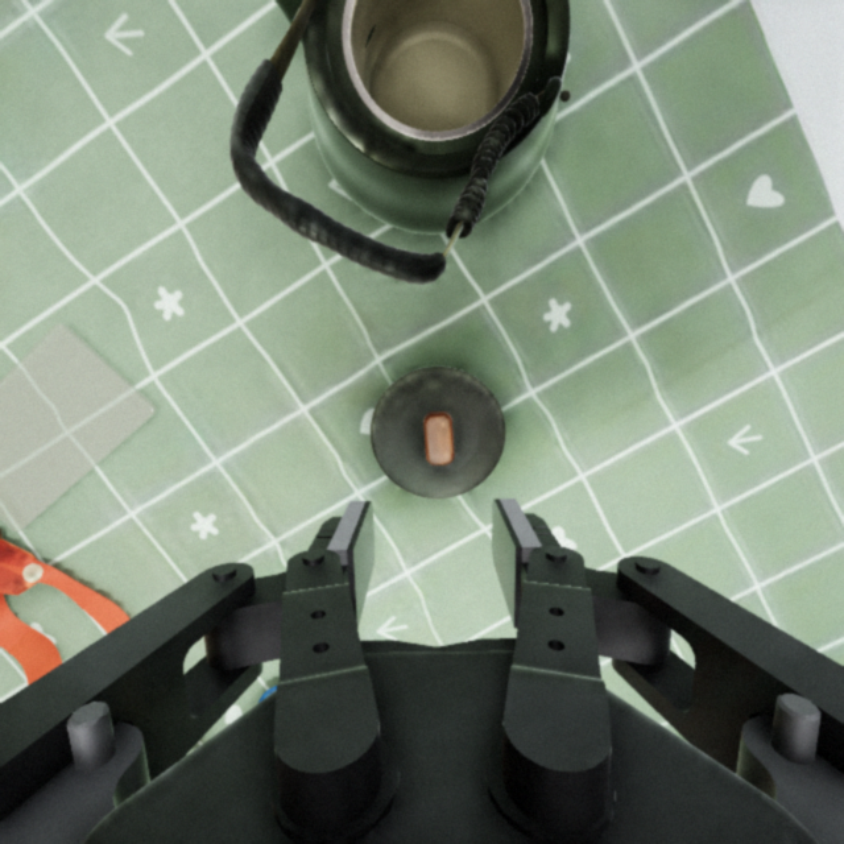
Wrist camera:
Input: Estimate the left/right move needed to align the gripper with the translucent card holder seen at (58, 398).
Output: 16.8 cm to the left
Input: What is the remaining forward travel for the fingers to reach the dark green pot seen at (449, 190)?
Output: roughly 2.8 cm
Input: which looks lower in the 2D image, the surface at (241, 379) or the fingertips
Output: the fingertips
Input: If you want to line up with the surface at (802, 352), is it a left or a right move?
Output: right
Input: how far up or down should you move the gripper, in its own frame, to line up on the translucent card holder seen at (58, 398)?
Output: 3.1 cm up
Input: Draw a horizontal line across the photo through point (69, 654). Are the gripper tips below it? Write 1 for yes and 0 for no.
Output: 0
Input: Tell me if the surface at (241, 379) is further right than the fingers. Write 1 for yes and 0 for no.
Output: 0
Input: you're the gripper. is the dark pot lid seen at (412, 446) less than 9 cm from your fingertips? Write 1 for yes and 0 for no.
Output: 1
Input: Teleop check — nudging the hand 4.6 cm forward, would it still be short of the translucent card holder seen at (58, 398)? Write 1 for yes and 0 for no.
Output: 1
